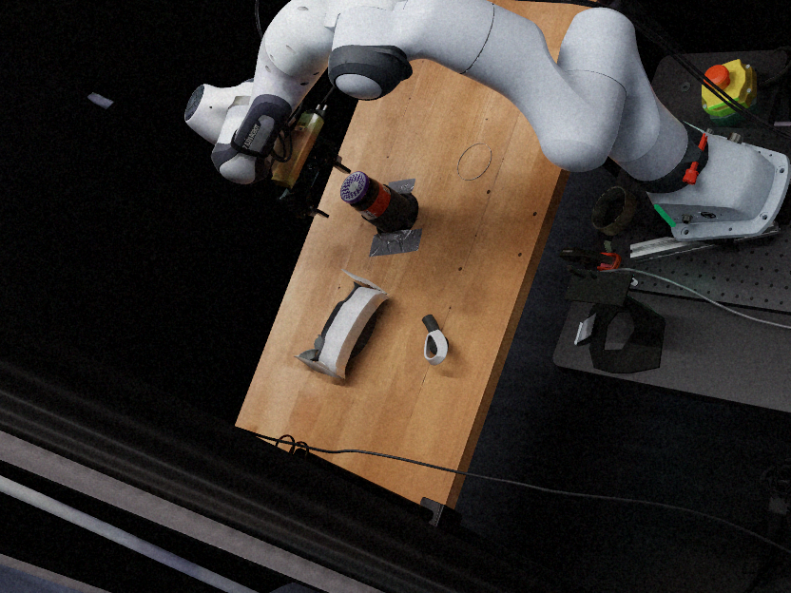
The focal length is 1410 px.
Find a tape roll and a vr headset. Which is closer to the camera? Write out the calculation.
Tape roll: at (626, 215), depth ≈ 238.8 cm
Vr headset: at (339, 345), depth ≈ 263.5 cm
Compare the depths: 238.8 < 263.5
Closer: tape roll
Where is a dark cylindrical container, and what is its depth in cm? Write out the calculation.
Location: (381, 197)
Opposite edges: (362, 215), (383, 185)
Apparent size = √((383 - 362)² + (215 - 185)²) = 37 px
True size ≈ 7.0 cm
Depth = focal length · true size / apparent size = 1410 · 7.0 / 37 = 266.8 cm
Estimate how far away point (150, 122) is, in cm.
302.4
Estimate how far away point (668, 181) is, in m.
2.173
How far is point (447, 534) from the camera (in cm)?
203.3
